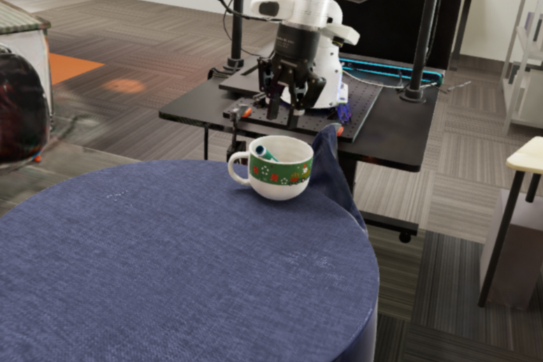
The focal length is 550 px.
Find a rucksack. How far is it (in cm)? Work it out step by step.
Pixel: (11, 132)
Opposite edges: (4, 168), (11, 51)
Apparent size = √((11 - 4)² + (168 - 51)²) = 117 px
True size ≈ 52.5 cm
Distance from the camera = focal length · true size / apparent size = 550 · 52.5 / 117 = 246.8 cm
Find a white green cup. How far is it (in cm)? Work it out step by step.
Pixel: (279, 179)
Opposite edges: (229, 158), (310, 174)
Apparent size = √((310 - 229)² + (174 - 158)²) = 83 px
True size ≈ 14.9 cm
Distance from the camera = focal length · true size / apparent size = 550 · 14.9 / 83 = 98.7 cm
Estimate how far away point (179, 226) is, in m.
0.90
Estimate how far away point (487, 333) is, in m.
1.81
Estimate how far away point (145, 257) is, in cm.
81.8
